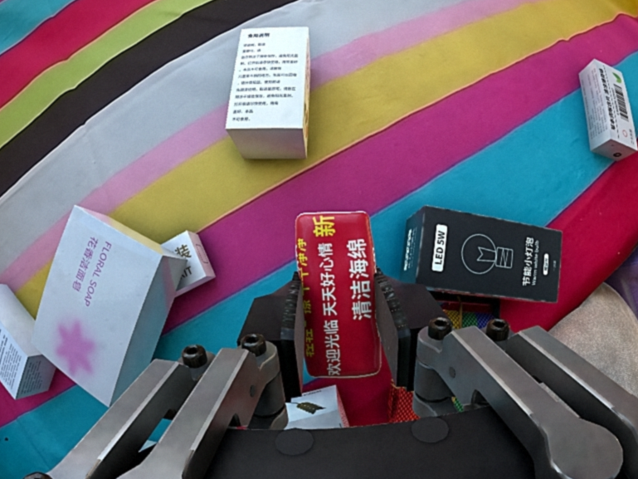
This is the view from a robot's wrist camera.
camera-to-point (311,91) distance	207 millimetres
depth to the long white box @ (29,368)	155 millimetres
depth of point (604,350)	157 millimetres
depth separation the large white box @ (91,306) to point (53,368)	39 millimetres
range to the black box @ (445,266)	152 millimetres
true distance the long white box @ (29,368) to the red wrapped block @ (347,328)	210 millimetres
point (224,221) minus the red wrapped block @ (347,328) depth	84 millimetres
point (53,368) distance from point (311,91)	267 millimetres
